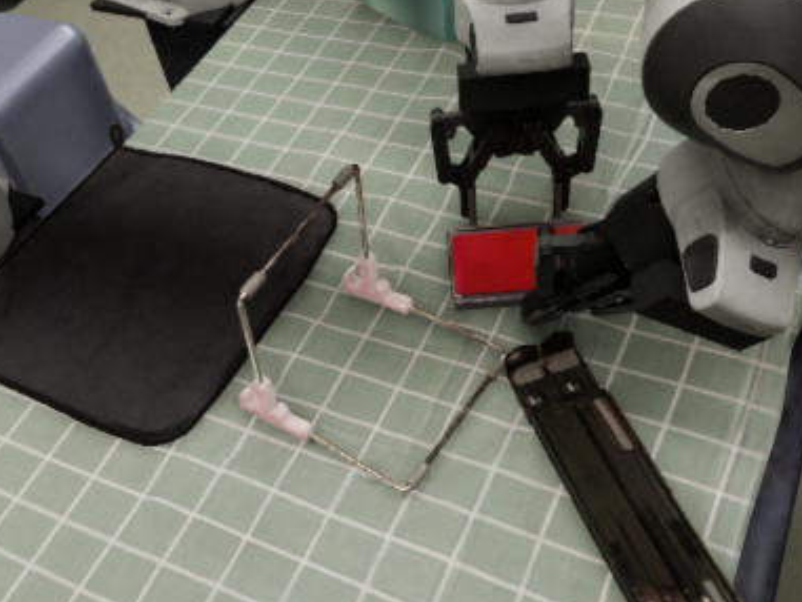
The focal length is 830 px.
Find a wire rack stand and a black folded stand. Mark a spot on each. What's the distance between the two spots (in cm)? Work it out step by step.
Wire rack stand: pixel (403, 304), depth ≈ 69.6 cm
Black folded stand: pixel (659, 544), depth ≈ 53.0 cm
Difference across the image ≈ 22.0 cm
Depth difference = 69.6 - 53.0 = 16.6 cm
Total distance = √(difference across the image² + depth difference²) = √(22.0² + 16.6²) = 27.6 cm
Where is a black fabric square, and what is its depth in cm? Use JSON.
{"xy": [112, 302], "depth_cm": 76.0}
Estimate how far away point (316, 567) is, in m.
0.576
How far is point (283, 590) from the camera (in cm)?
56.9
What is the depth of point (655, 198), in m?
0.525
